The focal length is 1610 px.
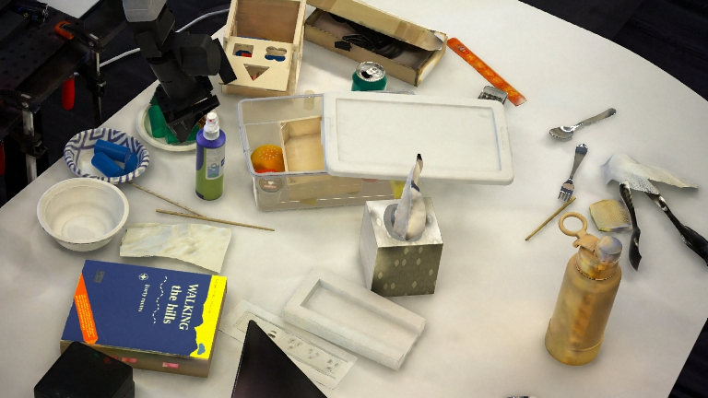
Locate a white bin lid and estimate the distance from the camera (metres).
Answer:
[475,155], 2.844 metres

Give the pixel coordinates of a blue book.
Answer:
[189,314]

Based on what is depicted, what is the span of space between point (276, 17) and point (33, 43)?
477mm

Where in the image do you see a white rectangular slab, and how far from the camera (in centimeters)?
(322, 296), 272.2 centimeters

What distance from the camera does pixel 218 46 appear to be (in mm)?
2871

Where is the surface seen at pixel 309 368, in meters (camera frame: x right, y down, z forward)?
(-0.073, 0.277, 2.623)

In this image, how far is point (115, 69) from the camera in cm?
421.4

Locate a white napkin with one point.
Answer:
[193,244]

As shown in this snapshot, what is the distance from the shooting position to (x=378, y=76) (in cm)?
296.5

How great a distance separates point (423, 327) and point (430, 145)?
0.346 meters

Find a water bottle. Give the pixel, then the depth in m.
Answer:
(580, 324), 2.600 m

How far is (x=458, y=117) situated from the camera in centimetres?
290.3

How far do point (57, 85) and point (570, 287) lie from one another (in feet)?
3.199

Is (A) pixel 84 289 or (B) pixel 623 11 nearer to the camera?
(A) pixel 84 289

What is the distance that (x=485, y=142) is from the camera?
9.413 ft

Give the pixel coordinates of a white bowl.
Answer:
[81, 228]

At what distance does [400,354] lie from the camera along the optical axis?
8.617 feet

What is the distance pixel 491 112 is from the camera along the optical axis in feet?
9.584

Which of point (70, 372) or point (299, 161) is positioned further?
point (299, 161)

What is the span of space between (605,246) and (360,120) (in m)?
0.562

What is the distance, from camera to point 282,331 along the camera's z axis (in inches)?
105.26

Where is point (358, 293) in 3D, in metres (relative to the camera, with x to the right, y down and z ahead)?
(0.007, 0.159, 2.712)

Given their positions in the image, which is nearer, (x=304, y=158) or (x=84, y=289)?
(x=84, y=289)
